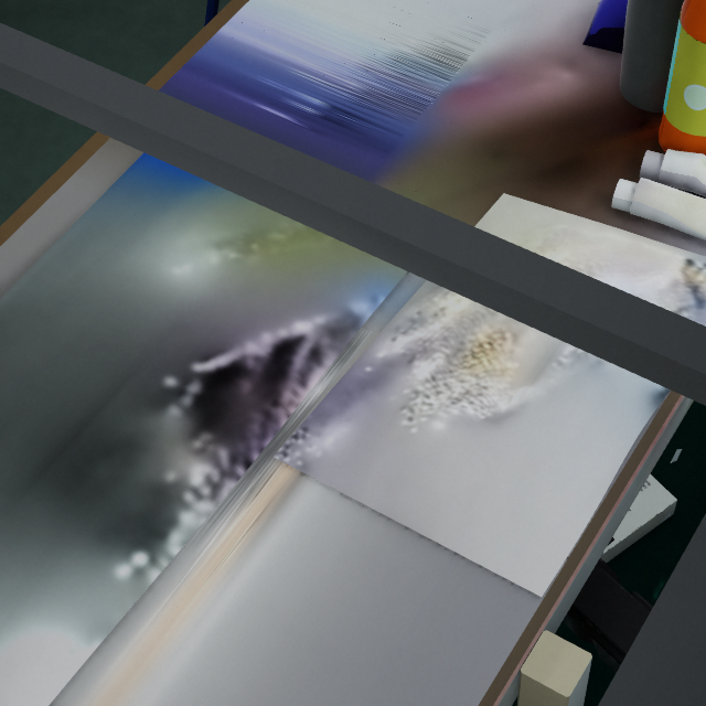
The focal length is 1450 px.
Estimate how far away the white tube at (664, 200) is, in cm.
129.7
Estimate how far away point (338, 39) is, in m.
1.474
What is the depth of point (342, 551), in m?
1.115
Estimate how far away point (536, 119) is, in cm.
139.3
